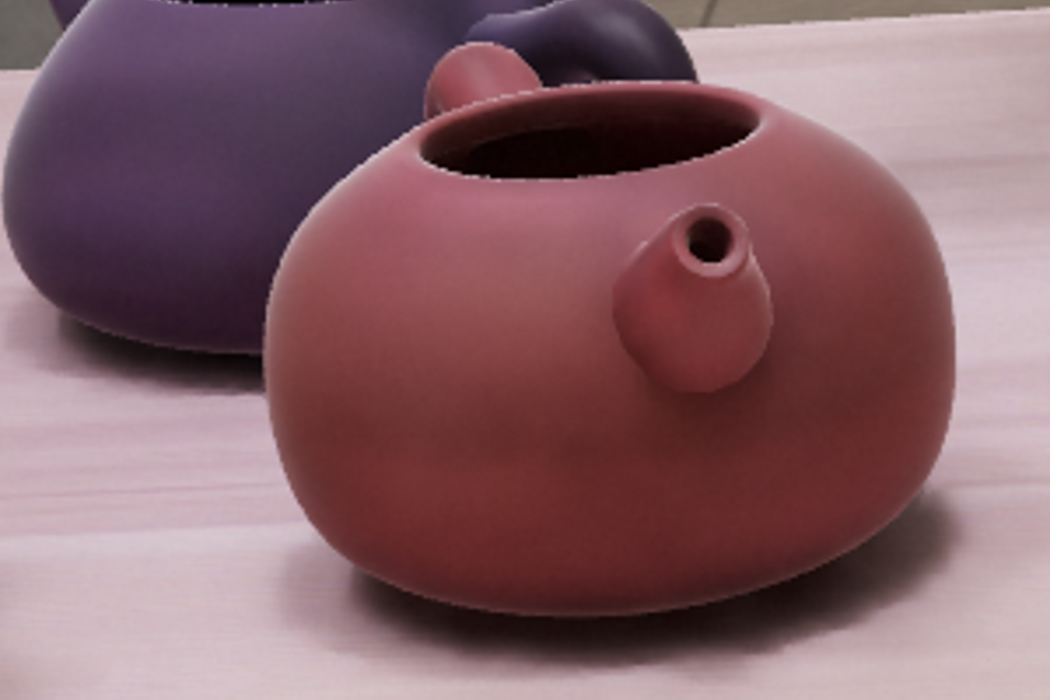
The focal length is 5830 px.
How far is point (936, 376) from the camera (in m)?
0.677
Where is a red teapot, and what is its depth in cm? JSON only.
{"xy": [603, 299], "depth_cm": 65.2}
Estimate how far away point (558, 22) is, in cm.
76.2
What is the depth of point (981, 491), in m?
0.708
